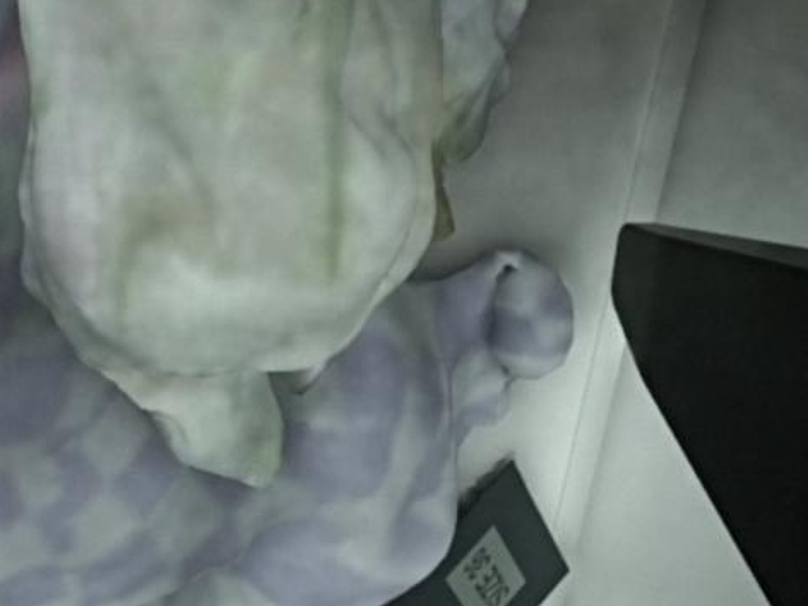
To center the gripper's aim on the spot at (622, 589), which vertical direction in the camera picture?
The gripper, to aim squarely at the spot at (622, 589), must move in the image down.

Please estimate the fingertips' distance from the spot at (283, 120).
The spot at (283, 120) lies roughly 16 millimeters from the fingertips.

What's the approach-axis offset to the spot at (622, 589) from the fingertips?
The along-axis distance from the fingertips to the spot at (622, 589) works out to 130 millimeters.

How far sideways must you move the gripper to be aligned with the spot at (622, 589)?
The horizontal offset in the image from the tool tip to the spot at (622, 589) is 99 millimeters to the right.

